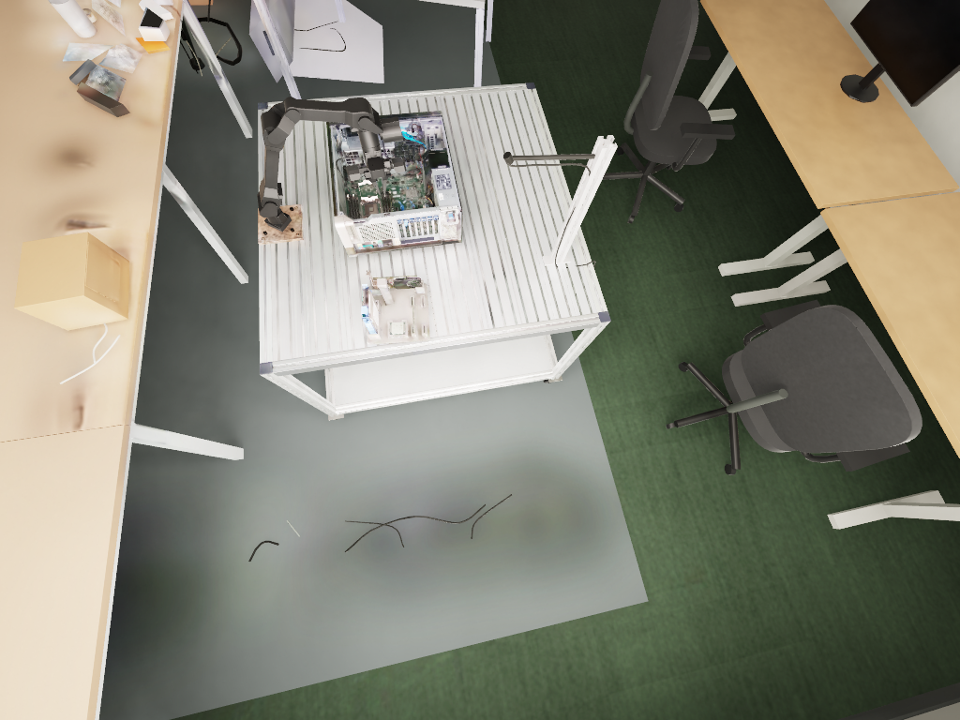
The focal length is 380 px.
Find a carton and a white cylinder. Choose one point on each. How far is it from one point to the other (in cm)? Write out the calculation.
Carton: at (78, 286), depth ≈ 117.7 cm
White cylinder: at (71, 15), depth ≈ 167.2 cm
Difference in the image plane ≈ 140.4 cm
Depth difference = 167.2 - 117.7 = 49.5 cm
Total distance = sqrt(difference in the image plane^2 + depth difference^2) = sqrt(140.4^2 + 49.5^2) = 148.9 cm
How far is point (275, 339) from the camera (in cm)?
125.9
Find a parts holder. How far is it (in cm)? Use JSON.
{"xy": [394, 310], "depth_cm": 131.1}
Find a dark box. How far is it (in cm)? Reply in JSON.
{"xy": [93, 93], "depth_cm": 159.7}
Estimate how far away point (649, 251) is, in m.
2.473
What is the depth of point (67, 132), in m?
1.573
